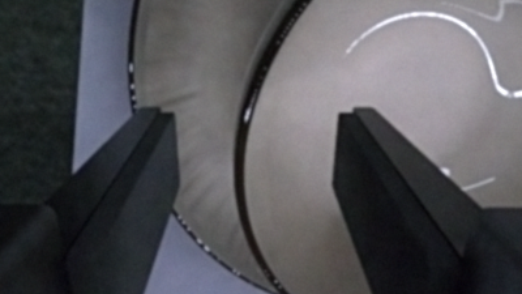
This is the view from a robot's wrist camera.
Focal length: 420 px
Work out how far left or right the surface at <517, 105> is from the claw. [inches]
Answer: Probably 3.4 inches right.
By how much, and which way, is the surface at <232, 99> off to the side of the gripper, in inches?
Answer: About 0.3 inches left, I think.
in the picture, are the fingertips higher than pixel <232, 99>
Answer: No.
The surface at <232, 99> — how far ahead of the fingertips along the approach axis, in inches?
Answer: Approximately 2.4 inches.
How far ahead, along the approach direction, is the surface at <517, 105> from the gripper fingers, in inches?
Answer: Something like 1.9 inches.
